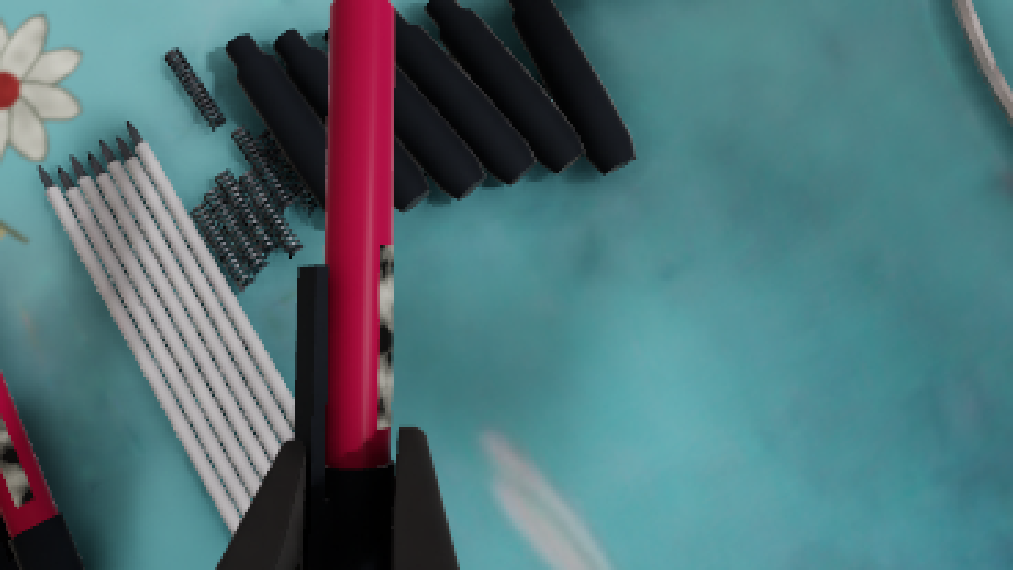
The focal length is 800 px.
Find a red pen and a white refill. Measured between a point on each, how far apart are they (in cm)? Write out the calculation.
Red pen: pixel (356, 475), depth ~ 10.6 cm
White refill: pixel (207, 265), depth ~ 18.4 cm
Gap in the image plane ~ 4.6 cm
Depth gap = 18.4 - 10.6 = 7.8 cm
Distance = sqrt(gap in the image plane**2 + depth gap**2) = sqrt(4.6**2 + 7.8**2) = 9.1 cm
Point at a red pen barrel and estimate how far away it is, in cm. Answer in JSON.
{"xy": [17, 510], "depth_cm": 16.8}
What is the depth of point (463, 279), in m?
0.185
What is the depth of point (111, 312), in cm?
18.3
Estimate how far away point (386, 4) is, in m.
0.119
